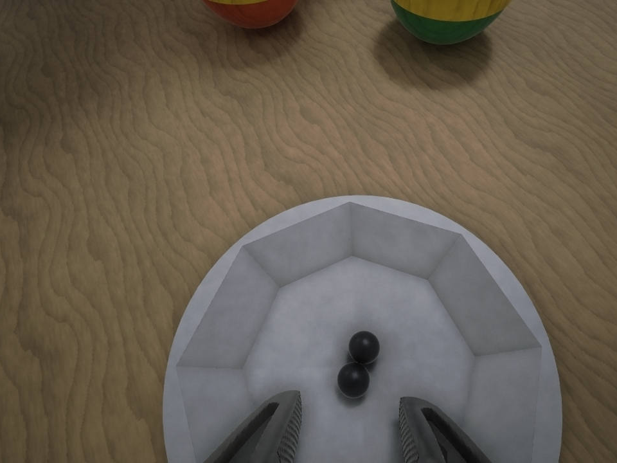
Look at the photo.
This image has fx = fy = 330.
Prompt: Out of the spot at (35, 136) and the black ball located at (357, 375), which one is the farther away?
Response: the spot at (35, 136)

Prompt: Check which of the spot at (501, 171) and the spot at (22, 173) is farther from the camera.
Response: the spot at (22, 173)

Prompt: Which is farther from the spot the photo was taken from, the spot at (124, 361) or the spot at (13, 227)?
Response: the spot at (13, 227)

Prompt: Order the spot at (592, 325) and the spot at (258, 119) by distance to the camera: which is closest?
Response: the spot at (592, 325)

Prompt: How far apart are the spot at (13, 227) and the black ball located at (357, 375) in real space, point to point, in meters? Roughly is fine.
Response: 0.15 m

Prompt: The spot at (501, 171) and the spot at (124, 361): distance, in meters? Roughly is fine.
Response: 0.16 m

Prompt: Could you work out the distance between the spot at (592, 325) and the spot at (35, 136), in meters? Roughly is fine.
Response: 0.25 m

